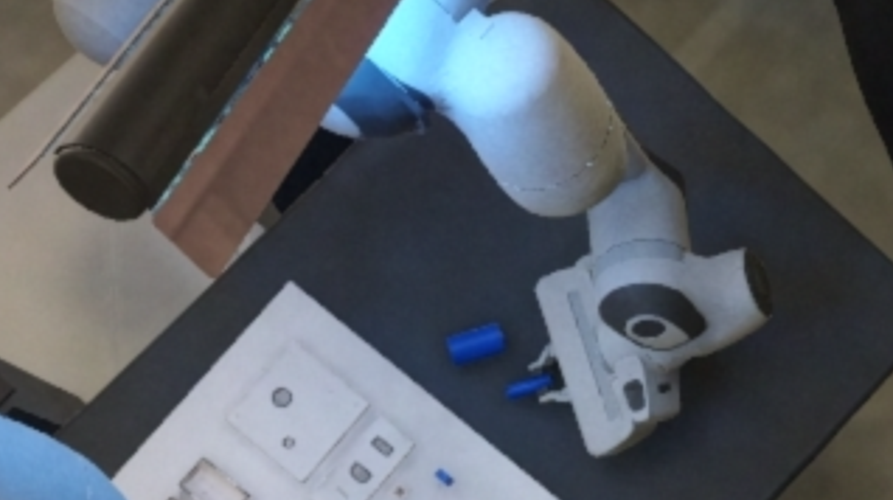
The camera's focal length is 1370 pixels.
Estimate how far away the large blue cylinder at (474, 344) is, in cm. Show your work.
Physical span ≈ 5.9 cm
Edges: (449, 352), (502, 336)
Span in pixels = sqrt((502 - 449)^2 + (352 - 336)^2) = 55 px
Distance from the camera = focal length * physical span / span in pixels = 1370 * 5.9 / 55 = 147.0 cm
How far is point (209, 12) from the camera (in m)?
0.690
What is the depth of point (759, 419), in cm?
151.4
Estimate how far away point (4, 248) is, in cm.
201.8
